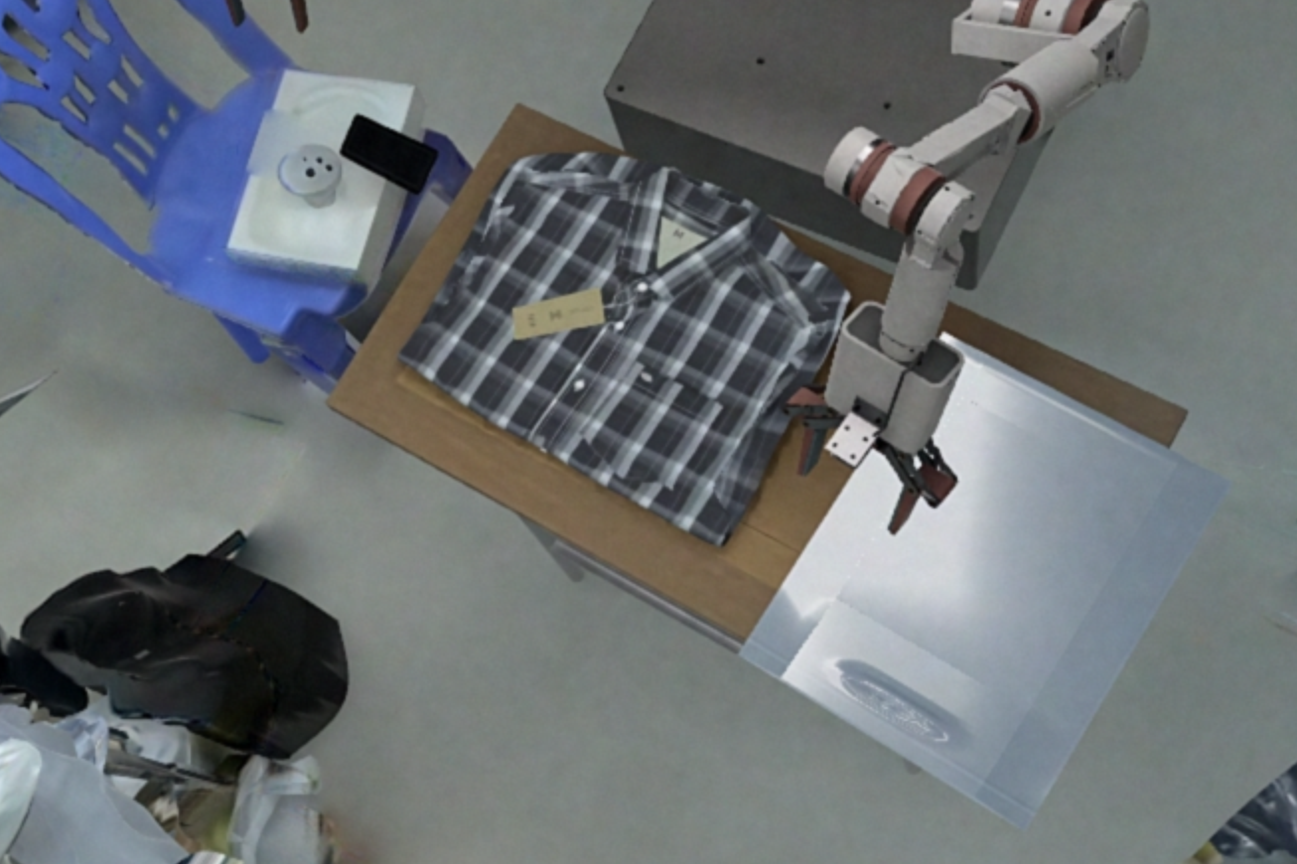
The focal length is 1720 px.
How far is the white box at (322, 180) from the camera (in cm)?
243.0
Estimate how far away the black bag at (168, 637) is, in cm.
253.4
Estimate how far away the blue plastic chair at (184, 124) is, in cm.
246.6
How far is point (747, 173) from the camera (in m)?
2.403
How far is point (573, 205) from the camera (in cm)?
190.9
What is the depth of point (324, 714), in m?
2.566
